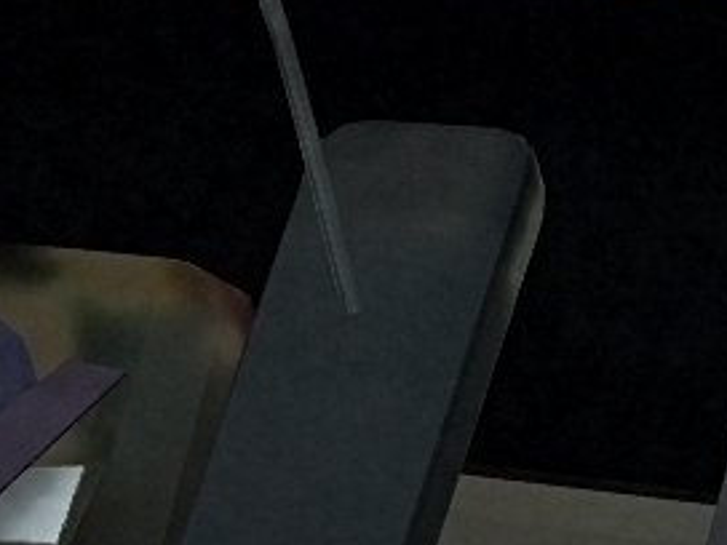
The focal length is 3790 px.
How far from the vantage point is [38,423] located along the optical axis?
1107 millimetres

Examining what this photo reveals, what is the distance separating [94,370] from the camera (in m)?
1.116

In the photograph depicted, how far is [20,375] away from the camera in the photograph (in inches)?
45.12

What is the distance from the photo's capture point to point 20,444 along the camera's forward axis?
1.104m
